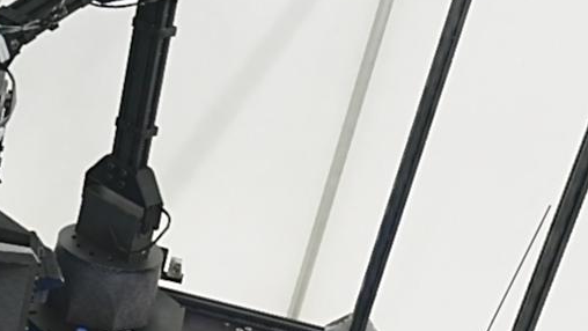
The distance from the camera to point column 132, row 273 comes out to 123 cm.
The distance from the camera to point column 114, row 175 comes out to 123 cm.
The distance from the camera to point column 558, row 244 comes out to 123 cm.
The distance from the camera to point column 146, row 178 comes out to 122 cm.
